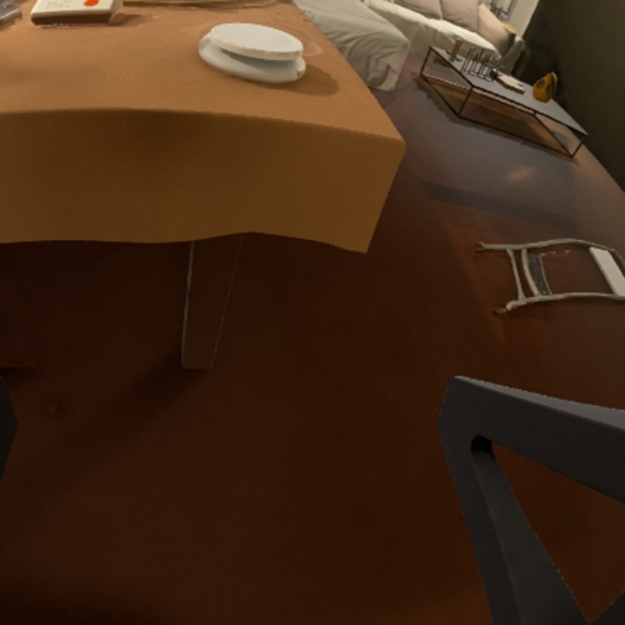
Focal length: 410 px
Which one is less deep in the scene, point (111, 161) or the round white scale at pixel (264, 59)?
Point (111, 161).
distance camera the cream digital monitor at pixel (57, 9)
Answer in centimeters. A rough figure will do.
38 centimeters.
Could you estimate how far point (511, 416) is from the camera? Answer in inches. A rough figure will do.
3 inches.
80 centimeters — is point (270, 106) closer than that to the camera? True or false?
True.
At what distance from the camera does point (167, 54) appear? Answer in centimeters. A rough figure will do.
39 centimeters.
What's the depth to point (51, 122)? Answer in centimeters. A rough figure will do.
28 centimeters.
